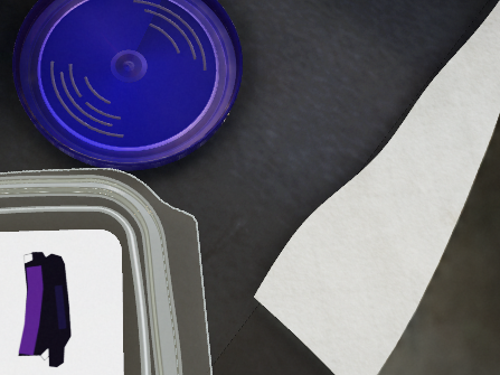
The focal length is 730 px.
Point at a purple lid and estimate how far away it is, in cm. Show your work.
Position in the image: (119, 81)
Endpoints: (12, 66), (242, 66)
Size in the image = 242 - 12 = 230 px
Physical size ≈ 8.7 cm
Depth = focal length * physical size / size in the image = 730 * 8.7 / 230 = 27.6 cm
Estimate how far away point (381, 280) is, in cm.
24.9
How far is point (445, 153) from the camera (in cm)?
26.6
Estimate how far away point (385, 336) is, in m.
0.242
